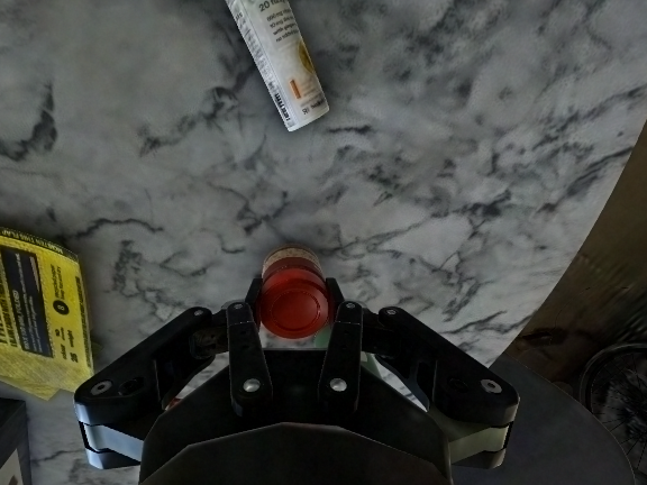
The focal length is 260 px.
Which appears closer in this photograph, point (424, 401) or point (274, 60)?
point (424, 401)

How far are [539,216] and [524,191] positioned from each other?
3.2cm

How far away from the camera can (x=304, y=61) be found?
0.451ft

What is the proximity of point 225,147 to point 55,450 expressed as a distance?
0.391 metres

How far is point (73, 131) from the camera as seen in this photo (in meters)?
0.144

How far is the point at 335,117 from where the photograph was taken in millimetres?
177

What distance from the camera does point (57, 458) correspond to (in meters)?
0.258

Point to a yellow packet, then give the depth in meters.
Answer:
(40, 333), 0.179 meters

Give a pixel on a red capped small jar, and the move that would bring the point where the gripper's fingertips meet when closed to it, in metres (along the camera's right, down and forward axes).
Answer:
(295, 258), offset (0.002, -0.022, -0.007)

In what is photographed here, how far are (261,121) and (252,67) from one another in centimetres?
3.0

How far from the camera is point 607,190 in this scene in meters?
0.249

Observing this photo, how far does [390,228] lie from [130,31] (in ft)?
0.704

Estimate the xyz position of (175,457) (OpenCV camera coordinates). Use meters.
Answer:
(-0.026, 0.038, 0.042)

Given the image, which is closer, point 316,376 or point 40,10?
point 316,376

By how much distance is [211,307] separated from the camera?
21.8 centimetres

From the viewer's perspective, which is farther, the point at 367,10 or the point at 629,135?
the point at 629,135

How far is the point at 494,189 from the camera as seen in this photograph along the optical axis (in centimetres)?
22.7

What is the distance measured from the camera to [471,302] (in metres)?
0.276

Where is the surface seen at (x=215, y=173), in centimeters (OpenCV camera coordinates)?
(-8.0, -4.9, 17.4)
